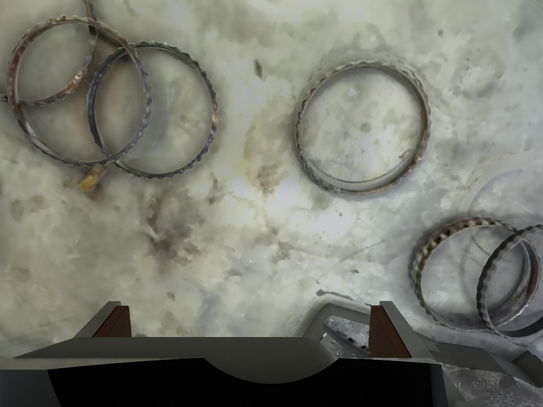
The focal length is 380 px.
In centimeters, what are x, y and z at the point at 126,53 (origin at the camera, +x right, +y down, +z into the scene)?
(-6.7, -7.0, 17.5)

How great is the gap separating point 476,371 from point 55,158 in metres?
0.232

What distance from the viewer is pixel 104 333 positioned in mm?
101

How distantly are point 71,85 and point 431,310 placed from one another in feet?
0.695

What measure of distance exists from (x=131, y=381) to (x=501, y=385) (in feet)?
0.759

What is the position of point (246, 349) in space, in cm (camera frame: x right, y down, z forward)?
(-0.2, 1.0, 2.6)

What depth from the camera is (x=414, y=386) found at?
0.016m

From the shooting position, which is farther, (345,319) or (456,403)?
(345,319)

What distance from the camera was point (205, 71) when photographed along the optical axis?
0.570ft

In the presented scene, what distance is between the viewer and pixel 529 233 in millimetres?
179

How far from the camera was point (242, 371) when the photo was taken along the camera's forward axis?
0.066 ft

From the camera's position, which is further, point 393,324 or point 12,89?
point 12,89

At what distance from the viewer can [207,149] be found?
7.16 inches

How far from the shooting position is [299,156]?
18.5cm

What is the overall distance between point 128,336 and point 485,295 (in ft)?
0.529

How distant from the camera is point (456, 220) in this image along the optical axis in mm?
192

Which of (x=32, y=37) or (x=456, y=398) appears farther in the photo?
(x=32, y=37)

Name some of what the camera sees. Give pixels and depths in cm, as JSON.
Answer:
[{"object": "single bangle", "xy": [425, 134], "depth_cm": 18.0}, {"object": "dark grey bangle", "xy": [490, 265], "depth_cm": 18.1}]
